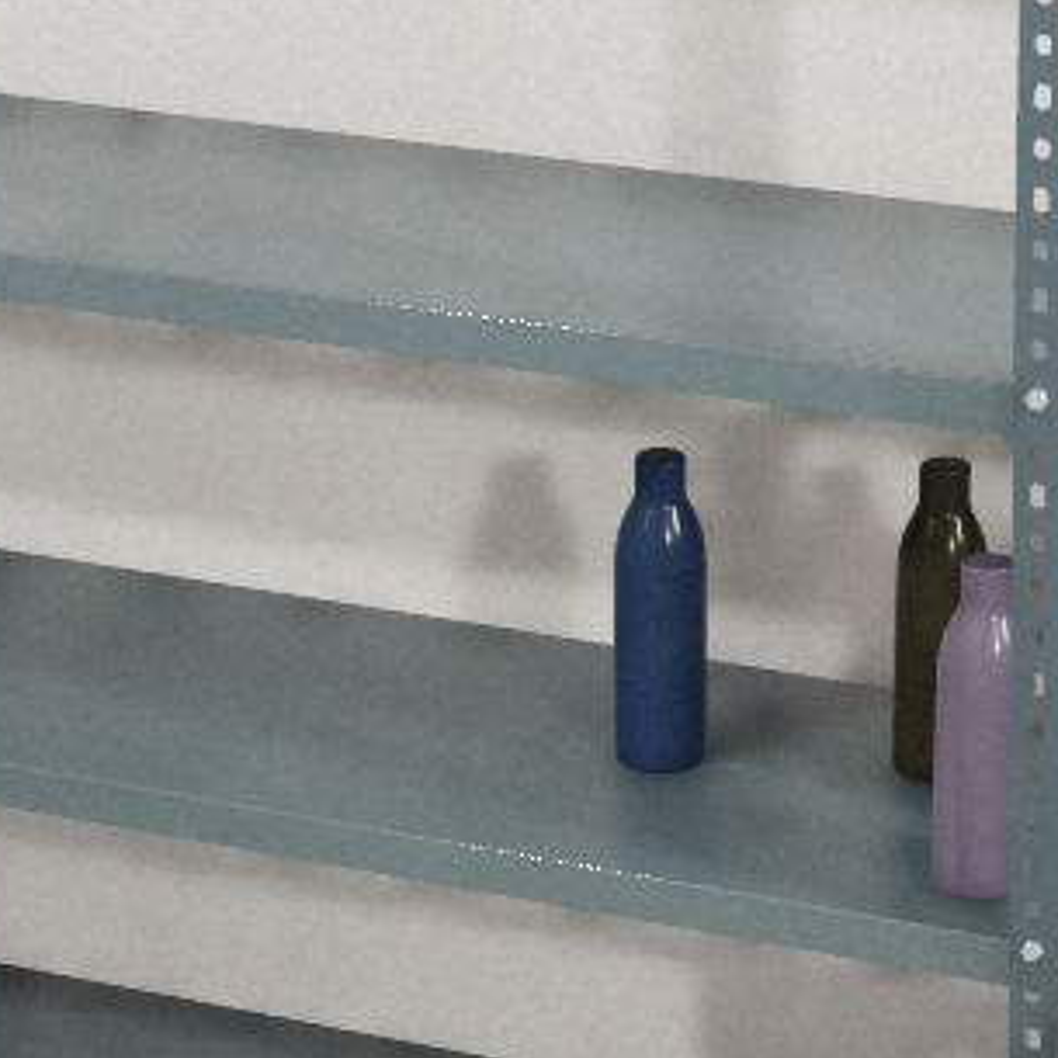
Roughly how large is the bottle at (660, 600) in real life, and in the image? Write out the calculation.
Physical span ~ 23.7 cm
Edges: (660, 448), (660, 773)
Span in the image = 773 - 448 = 325 px
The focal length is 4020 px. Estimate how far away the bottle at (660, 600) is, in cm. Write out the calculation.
Depth = focal length * physical span / span in the image = 4020 * 23.7 / 325 = 293.2 cm
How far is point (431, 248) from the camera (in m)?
2.740
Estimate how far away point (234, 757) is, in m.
2.875
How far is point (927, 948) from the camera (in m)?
2.649
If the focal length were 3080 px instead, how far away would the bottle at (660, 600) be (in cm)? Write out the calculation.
Depth = focal length * physical span / span in the image = 3080 * 23.7 / 325 = 224.6 cm
